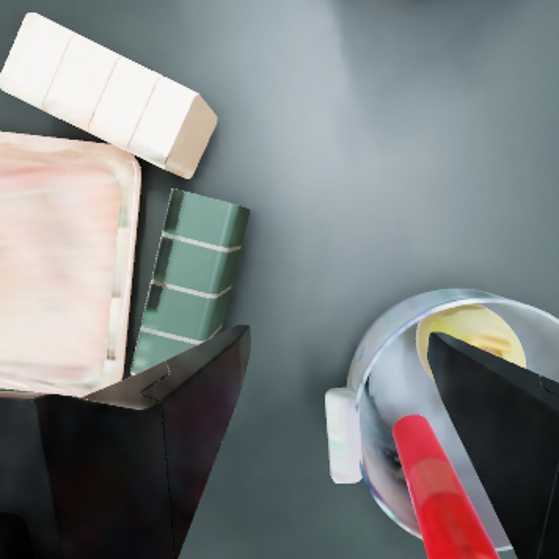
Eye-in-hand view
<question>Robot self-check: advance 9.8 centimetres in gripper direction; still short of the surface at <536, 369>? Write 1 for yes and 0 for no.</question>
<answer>0</answer>
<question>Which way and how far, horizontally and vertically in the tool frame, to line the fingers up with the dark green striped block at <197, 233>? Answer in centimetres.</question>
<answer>It's 6.7 centimetres to the left and 3.0 centimetres up in the gripper's frame.</answer>
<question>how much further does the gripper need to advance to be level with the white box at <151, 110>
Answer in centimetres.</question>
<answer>Around 5.9 centimetres forward.</answer>
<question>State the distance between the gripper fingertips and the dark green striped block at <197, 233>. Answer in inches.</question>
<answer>It measures 3.5 inches.</answer>
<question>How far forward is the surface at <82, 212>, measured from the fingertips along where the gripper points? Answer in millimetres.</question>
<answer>85 millimetres forward.</answer>
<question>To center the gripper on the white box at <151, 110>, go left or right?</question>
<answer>The white box at <151, 110>? left.</answer>
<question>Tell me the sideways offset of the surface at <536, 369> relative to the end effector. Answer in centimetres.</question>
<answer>About 11.9 centimetres to the right, I think.</answer>
